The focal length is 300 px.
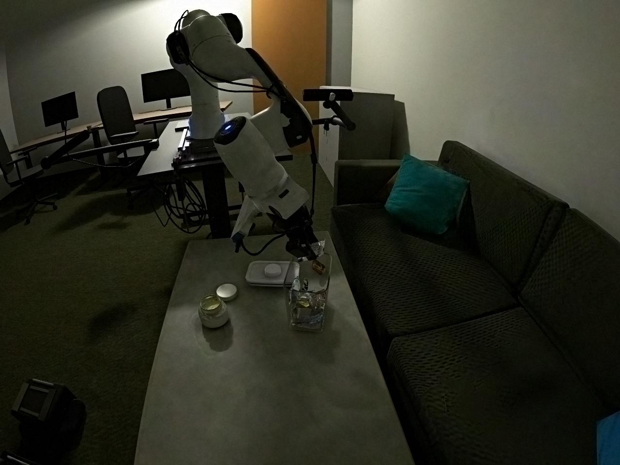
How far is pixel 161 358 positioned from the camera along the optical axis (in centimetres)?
63.3

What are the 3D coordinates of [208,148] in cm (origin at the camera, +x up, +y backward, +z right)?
(32.9, -109.0, -39.9)

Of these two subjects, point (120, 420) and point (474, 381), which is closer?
point (474, 381)

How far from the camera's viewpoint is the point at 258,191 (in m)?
0.530

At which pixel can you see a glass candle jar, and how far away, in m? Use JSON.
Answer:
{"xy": [211, 317], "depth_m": 0.713}

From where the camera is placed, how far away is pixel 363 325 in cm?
75.3

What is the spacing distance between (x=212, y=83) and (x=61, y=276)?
1.666 metres

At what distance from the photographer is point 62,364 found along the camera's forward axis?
0.965 meters

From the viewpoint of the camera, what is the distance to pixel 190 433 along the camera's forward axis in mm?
474

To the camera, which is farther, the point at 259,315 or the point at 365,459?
the point at 259,315

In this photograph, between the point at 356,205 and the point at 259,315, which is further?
the point at 356,205

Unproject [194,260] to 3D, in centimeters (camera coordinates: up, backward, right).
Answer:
(-9.9, -99.5, -40.7)

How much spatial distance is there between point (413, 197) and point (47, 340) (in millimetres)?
1951

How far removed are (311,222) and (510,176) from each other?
0.816 metres

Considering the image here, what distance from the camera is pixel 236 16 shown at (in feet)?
2.093

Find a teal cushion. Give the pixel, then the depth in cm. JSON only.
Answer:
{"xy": [419, 199], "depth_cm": 114.5}

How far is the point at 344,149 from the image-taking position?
232.3cm

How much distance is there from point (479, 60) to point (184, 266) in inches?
66.50

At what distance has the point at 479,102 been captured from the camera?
128.7cm
